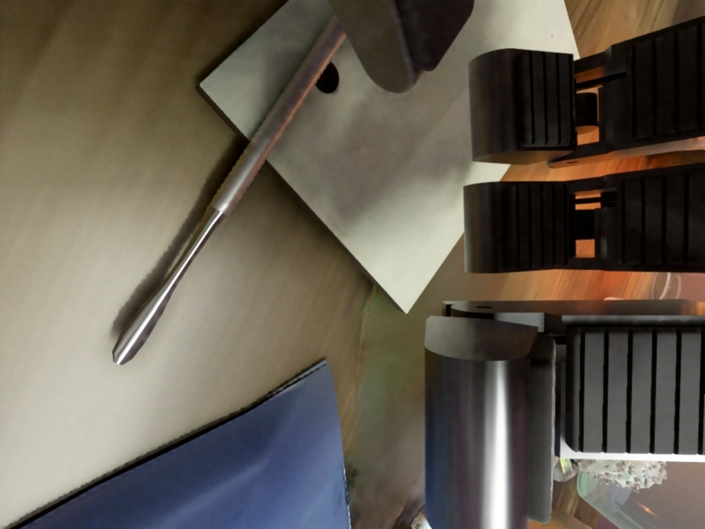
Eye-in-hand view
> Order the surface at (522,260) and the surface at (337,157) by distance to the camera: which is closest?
the surface at (522,260)
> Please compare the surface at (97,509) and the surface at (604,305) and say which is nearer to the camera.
the surface at (604,305)
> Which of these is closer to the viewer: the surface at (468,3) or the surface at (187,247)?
the surface at (468,3)
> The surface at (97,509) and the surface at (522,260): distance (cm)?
12.5 cm
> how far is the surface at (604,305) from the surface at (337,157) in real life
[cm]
8.2 cm
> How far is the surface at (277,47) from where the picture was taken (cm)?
10.3 cm
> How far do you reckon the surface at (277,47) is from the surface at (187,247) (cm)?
5.9 cm
